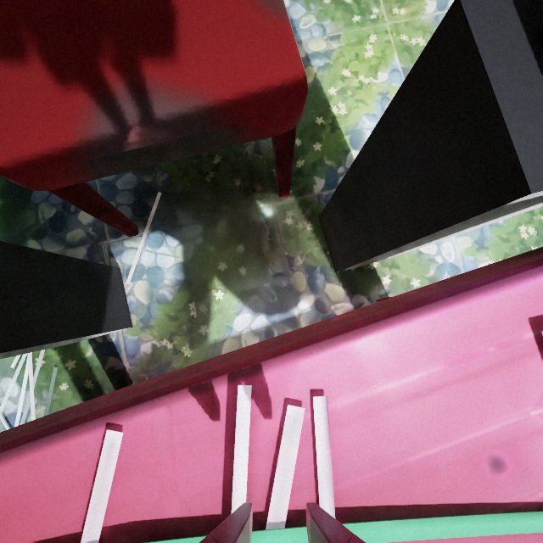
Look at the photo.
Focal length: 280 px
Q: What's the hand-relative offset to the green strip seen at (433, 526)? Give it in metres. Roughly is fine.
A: right: 0.08, then down: 0.02, then forward: 0.02
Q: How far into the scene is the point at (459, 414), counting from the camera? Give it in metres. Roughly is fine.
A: 0.16
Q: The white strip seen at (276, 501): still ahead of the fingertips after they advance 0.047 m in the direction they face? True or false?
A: False.
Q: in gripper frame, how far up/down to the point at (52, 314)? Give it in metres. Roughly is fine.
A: up: 0.07
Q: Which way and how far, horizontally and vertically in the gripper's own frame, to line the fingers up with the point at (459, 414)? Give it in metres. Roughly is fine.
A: right: 0.10, then up: 0.03
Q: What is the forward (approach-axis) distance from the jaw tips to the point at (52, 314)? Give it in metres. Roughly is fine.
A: 0.28
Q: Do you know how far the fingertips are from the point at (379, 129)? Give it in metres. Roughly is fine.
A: 0.35
